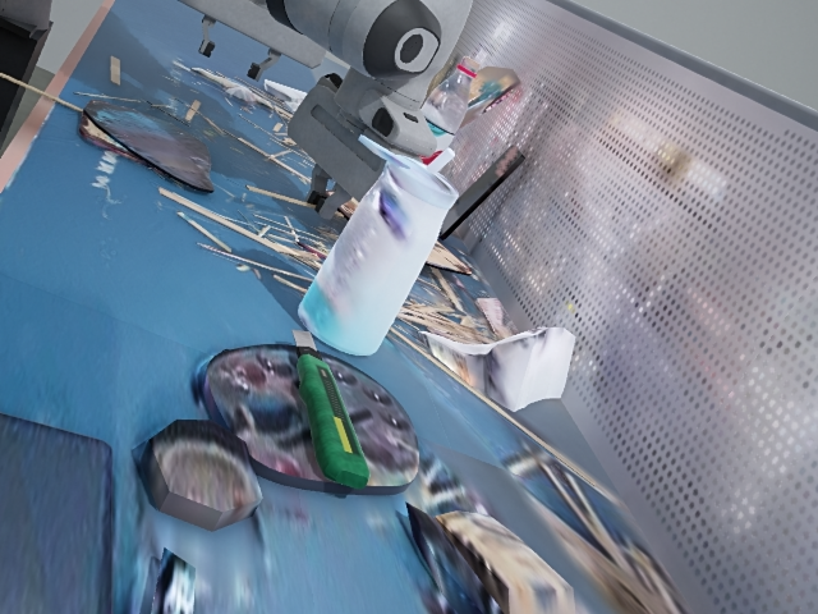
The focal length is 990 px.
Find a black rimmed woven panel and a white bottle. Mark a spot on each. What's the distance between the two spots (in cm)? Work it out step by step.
Black rimmed woven panel: pixel (177, 163), depth ≈ 105.7 cm
White bottle: pixel (371, 248), depth ≈ 82.7 cm
Offset across the image ≈ 24.0 cm
Depth offset = 105.7 − 82.7 = 23.0 cm
Straight-line distance = √(offset across the image² + depth offset²) = √(24.0² + 23.0²) = 33.2 cm
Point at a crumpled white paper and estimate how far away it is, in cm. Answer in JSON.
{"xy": [495, 370], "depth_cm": 94.9}
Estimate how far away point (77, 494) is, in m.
0.50
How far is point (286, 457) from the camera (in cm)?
63.5
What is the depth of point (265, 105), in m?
1.57
